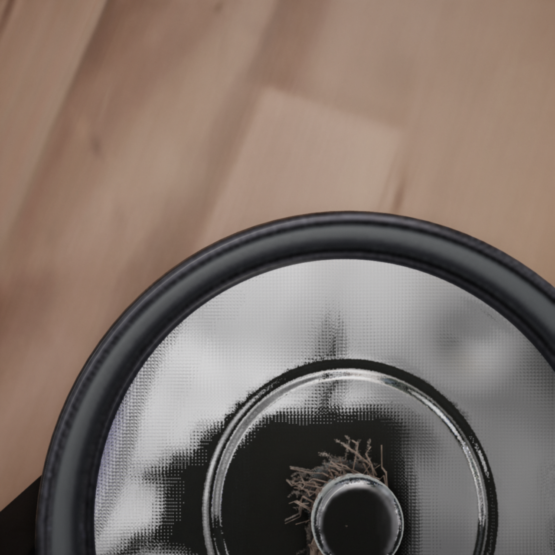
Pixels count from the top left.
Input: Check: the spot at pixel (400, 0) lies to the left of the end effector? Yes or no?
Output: no
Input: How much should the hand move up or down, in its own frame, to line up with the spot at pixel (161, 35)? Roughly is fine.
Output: 6 centimeters up
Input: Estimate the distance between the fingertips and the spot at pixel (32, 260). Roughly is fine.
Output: 10 centimeters
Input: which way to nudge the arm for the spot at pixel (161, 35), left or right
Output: left
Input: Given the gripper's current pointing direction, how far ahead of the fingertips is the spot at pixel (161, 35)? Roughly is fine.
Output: 11 centimeters
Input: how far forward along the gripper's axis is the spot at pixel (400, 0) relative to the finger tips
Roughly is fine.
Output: 12 centimeters
